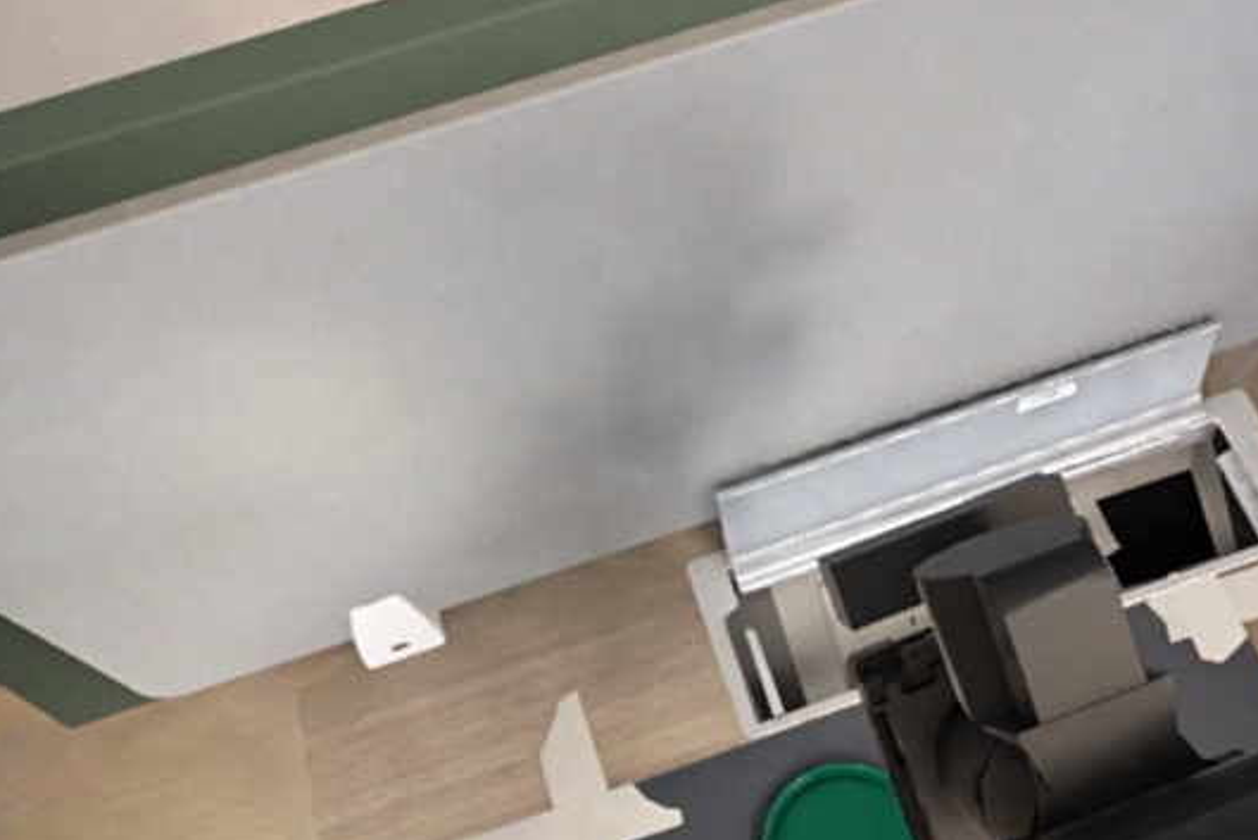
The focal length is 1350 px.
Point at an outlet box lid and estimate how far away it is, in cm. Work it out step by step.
Pixel: (833, 505)
Edges: (725, 545), (1202, 378)
Size in pixels = √((1202 - 725)² + (545 - 378)²) = 505 px
True size ≈ 30.6 cm
Distance = focal length × true size / size in pixels = 1350 × 30.6 / 505 = 81.8 cm
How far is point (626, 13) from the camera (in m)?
0.450
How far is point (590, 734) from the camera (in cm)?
77.1
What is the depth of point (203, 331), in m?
0.506
